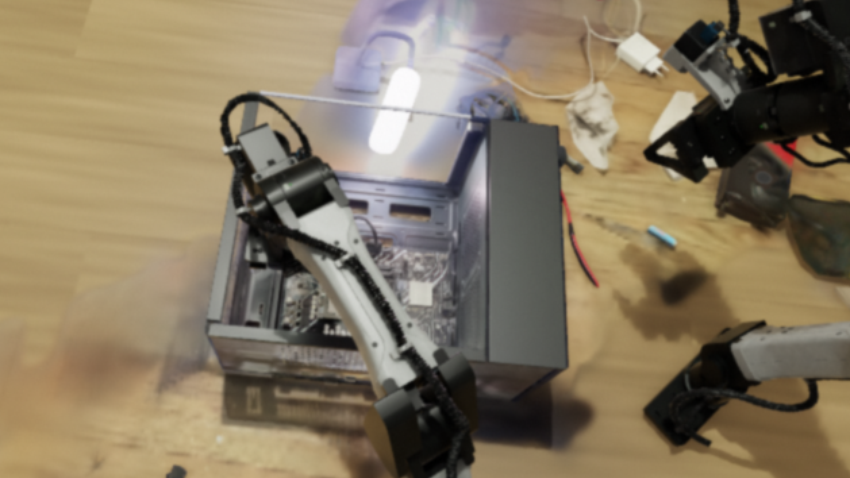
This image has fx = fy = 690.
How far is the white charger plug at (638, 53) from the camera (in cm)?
123.9
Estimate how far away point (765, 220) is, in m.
1.13
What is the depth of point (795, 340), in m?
0.78
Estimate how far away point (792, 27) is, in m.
0.63
